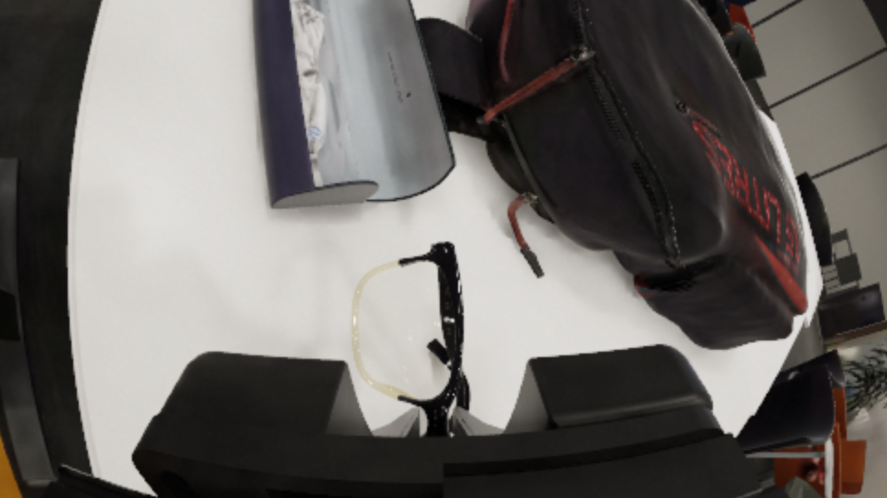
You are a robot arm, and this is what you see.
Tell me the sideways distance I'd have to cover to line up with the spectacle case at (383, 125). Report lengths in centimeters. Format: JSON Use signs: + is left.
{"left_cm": 3.1}

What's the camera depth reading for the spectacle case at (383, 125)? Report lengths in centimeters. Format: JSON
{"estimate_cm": 28.8}

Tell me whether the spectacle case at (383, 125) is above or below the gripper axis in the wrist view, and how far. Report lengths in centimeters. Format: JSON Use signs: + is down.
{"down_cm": -5.9}

